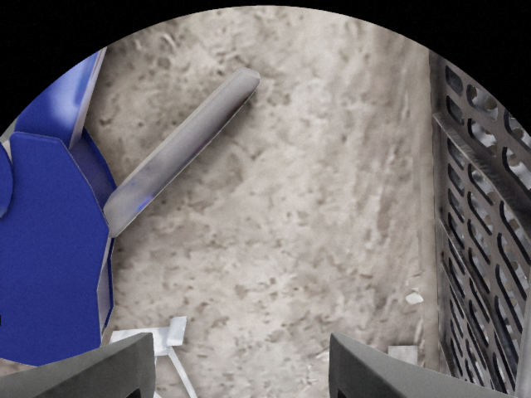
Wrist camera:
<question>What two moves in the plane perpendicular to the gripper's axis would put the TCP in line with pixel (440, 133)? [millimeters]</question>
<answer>104 mm to the right, then 27 mm up</answer>
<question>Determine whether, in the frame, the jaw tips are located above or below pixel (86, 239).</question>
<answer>below</answer>
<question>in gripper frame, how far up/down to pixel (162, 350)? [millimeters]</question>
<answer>121 mm down</answer>
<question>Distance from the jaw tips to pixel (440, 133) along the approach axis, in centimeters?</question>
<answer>around 18.6 cm</answer>
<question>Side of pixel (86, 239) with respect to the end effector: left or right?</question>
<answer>left</answer>
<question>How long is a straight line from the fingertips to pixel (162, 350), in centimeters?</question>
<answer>around 24.5 cm</answer>
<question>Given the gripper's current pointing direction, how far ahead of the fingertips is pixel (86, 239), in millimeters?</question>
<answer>around 158 mm</answer>
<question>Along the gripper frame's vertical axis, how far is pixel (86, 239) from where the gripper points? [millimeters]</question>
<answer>26 mm down</answer>
